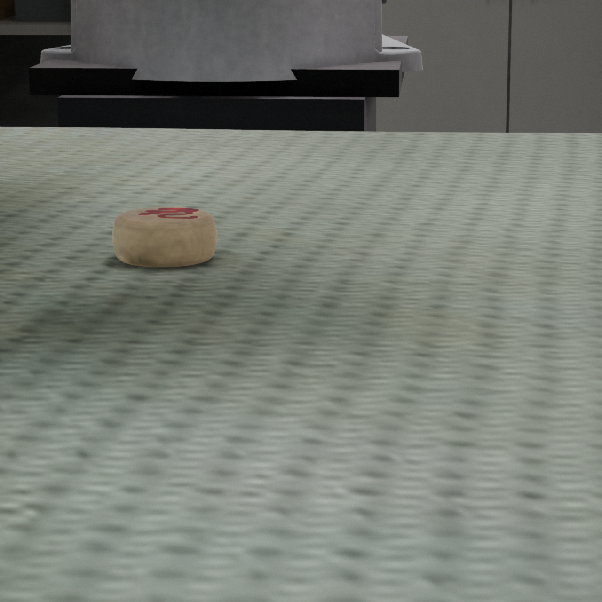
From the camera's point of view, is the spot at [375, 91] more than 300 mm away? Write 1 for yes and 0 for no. 1
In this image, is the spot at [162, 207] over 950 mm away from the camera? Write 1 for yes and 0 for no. 0
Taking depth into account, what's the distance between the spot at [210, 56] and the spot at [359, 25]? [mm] 77 mm
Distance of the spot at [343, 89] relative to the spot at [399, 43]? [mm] 103 mm
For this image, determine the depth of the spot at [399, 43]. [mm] 867 mm
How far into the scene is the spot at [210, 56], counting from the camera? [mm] 769 mm
